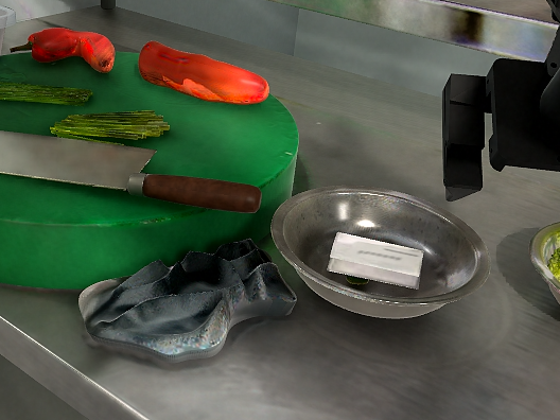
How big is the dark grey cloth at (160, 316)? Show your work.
True size ≈ 16.5 cm
Endpoints: (96, 341), (279, 272)
Size in the image = √((279 - 96)² + (341 - 272)²) = 196 px
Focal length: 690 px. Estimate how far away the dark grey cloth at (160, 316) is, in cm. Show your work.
Distance = focal length · true size / size in the image = 690 · 16.5 / 196 = 58.1 cm
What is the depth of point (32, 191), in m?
0.61
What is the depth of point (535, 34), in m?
0.67
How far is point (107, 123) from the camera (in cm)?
72.7
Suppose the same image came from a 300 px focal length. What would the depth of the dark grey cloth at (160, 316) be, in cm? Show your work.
Distance = focal length · true size / size in the image = 300 · 16.5 / 196 = 25.3 cm
